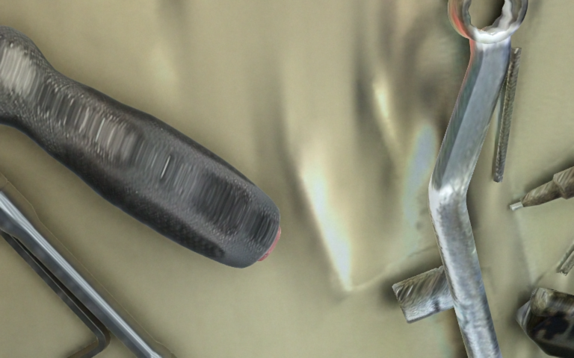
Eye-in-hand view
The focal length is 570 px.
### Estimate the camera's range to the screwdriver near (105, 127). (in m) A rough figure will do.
0.17 metres

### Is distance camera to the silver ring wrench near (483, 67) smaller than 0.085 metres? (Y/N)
N

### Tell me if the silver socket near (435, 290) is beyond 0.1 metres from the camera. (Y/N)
Y

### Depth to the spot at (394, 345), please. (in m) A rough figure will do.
0.24 metres

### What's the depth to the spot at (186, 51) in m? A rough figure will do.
0.18 metres

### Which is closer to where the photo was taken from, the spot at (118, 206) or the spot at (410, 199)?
the spot at (118, 206)

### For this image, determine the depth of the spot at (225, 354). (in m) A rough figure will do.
0.23 metres

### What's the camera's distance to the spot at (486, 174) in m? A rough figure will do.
0.21 metres

